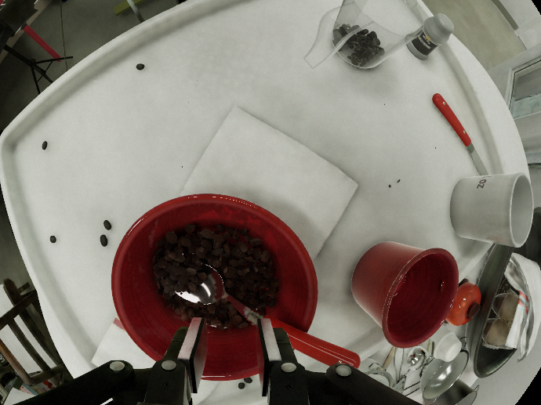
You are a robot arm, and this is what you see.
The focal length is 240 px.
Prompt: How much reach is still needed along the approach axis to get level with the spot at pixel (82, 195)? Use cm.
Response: approximately 11.7 cm

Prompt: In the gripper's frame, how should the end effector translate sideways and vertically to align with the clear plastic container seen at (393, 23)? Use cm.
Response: right: 17.1 cm; up: 25.9 cm

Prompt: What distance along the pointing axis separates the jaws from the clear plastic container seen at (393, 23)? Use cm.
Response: approximately 6.7 cm

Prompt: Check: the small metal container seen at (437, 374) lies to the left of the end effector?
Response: no

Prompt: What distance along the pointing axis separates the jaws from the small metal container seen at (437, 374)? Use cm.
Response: approximately 10.5 cm

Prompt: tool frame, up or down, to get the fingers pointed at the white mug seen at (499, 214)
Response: up

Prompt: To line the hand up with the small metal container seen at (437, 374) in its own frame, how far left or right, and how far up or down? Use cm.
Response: right: 32.8 cm; down: 22.4 cm

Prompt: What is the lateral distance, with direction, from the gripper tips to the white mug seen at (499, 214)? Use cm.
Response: right: 26.7 cm

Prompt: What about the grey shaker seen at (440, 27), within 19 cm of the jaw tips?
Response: no

